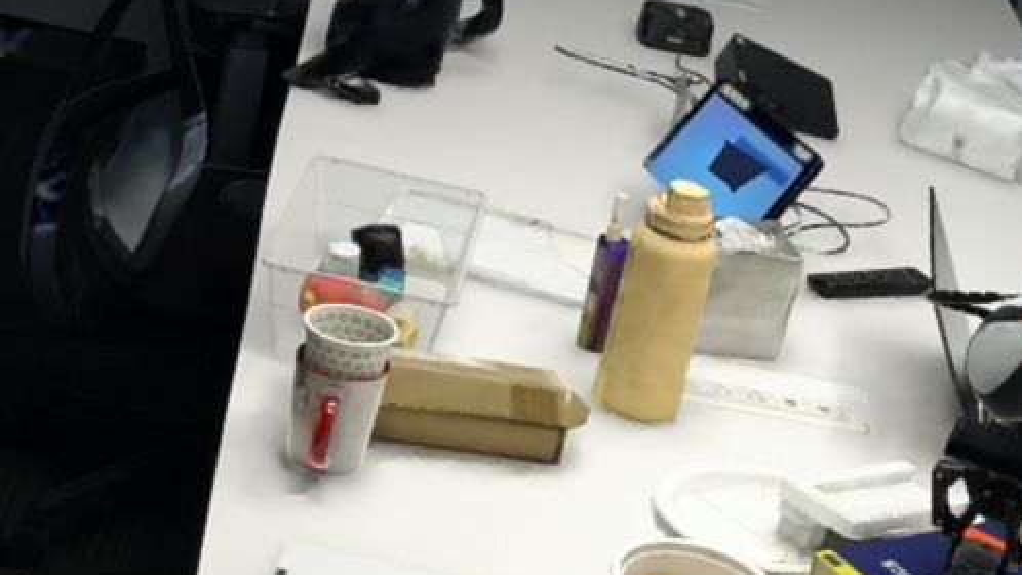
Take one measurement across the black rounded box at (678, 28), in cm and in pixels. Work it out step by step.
True span ~ 11.3 cm
Edge pixels: (638, 21), (711, 35)
Span in pixels = sqrt((711 - 638)**2 + (35 - 21)**2) = 74 px
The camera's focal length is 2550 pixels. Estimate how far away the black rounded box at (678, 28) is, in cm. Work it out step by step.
Distance from the camera = focal length * true span / span in pixels = 2550 * 11.3 / 74 = 389.4 cm
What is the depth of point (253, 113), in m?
3.917
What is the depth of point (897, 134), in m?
3.807
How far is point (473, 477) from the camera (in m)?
2.512
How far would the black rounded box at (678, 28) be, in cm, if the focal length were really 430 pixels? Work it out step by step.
Distance from the camera = focal length * true span / span in pixels = 430 * 11.3 / 74 = 65.7 cm
